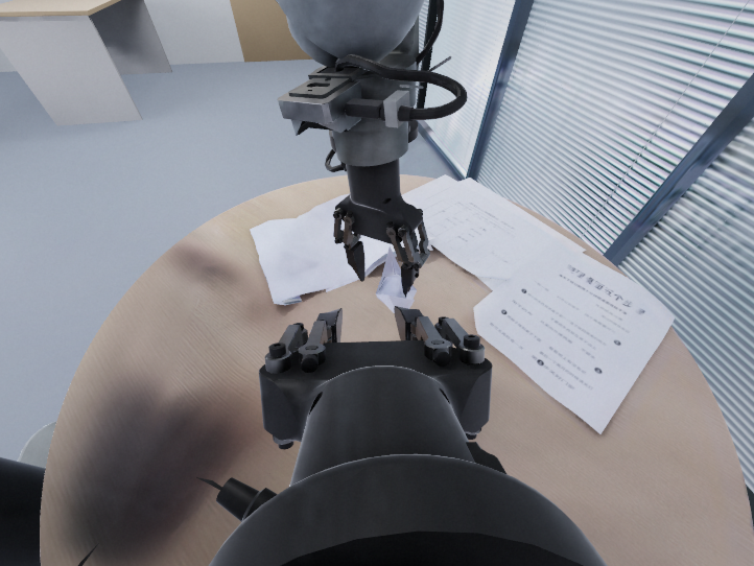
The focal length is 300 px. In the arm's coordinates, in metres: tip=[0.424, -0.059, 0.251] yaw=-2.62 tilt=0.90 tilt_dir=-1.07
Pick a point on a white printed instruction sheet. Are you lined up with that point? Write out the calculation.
White printed instruction sheet: at (565, 306)
Spot straight below the gripper: (366, 396)
Gap right in the image ≈ 0.315 m
Gap up in the image ≈ 0.125 m
Image right, in the arm's axes = (cos(yaw), sin(yaw)) = (cos(-2.62), sin(-2.62)) = (-0.867, -0.498)
Image up, in the arm's axes = (-sin(yaw), cos(yaw)) = (0.498, -0.867)
Move = gap right × image right + gap up × image up = 0.315 × (-0.867, -0.498) + 0.125 × (0.498, -0.867) = (-0.211, -0.265) m
Target = tip + move = (0.424, -0.059) + (-0.211, -0.265) = (0.213, -0.324) m
Length of the move = √((-0.211)² + (-0.265)²) = 0.339 m
Lined up (within 0.02 m)? 0.339 ≥ 0.02, so no
